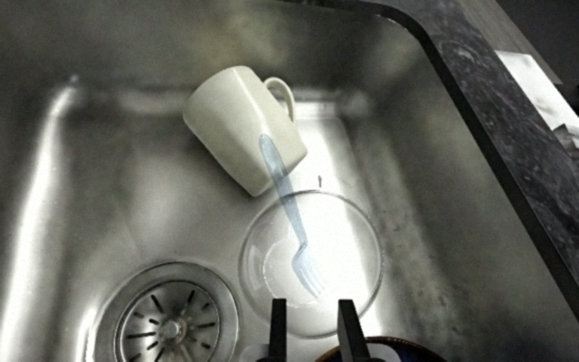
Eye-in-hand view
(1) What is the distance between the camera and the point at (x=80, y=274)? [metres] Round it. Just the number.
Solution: 0.24
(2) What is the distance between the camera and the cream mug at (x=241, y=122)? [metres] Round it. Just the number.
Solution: 0.26
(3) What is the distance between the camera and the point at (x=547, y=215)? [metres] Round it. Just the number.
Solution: 0.21
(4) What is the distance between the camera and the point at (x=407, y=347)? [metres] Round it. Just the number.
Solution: 0.26
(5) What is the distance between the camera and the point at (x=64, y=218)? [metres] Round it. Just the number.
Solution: 0.26
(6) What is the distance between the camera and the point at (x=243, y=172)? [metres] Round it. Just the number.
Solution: 0.28
